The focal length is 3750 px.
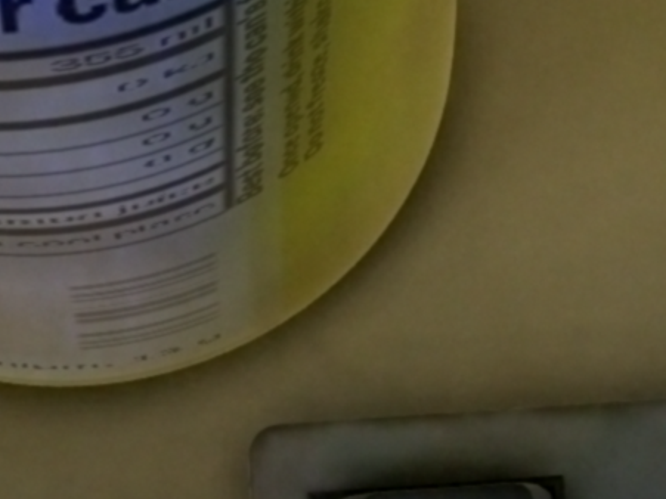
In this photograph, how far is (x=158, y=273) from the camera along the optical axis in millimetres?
286

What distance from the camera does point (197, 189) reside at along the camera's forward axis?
10.52 inches

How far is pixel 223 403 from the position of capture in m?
0.330

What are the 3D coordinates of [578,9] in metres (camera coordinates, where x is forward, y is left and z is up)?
(0.339, -0.022, 0.022)

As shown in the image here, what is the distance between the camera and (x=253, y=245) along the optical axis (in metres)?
0.290

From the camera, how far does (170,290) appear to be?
292 mm

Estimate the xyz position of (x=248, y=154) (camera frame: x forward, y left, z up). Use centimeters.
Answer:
(26.5, 0.6, 0.7)

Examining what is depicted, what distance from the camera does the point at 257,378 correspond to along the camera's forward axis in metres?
0.330

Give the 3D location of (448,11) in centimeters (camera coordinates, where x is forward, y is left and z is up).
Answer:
(30.0, -0.9, 1.9)

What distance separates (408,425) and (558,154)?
45mm

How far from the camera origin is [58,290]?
11.26 inches

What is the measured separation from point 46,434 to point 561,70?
5.6 centimetres

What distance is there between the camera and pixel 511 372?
33.1 cm

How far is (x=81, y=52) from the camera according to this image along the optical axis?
22.8 cm
